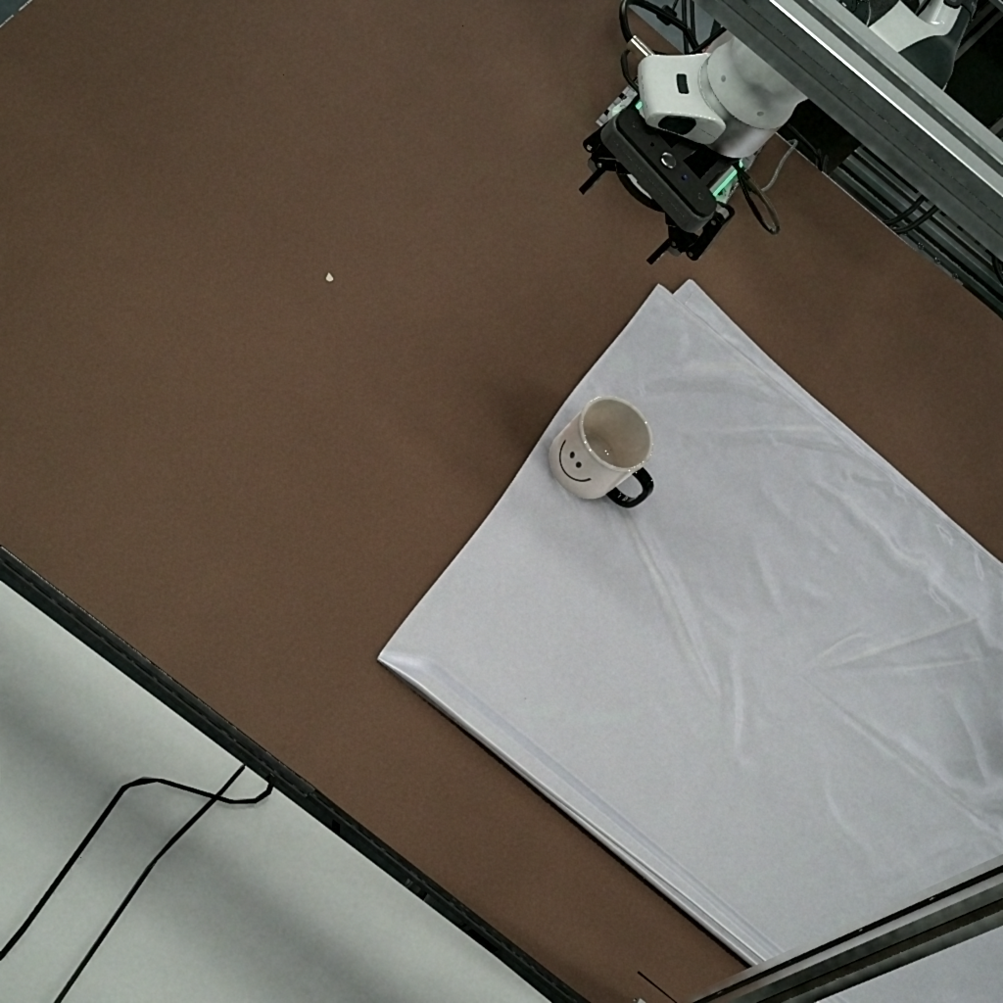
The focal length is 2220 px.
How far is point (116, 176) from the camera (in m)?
2.476
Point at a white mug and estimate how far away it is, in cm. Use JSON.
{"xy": [583, 457], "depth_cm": 250.9}
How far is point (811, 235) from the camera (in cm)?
292.3
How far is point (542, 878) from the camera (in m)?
2.349
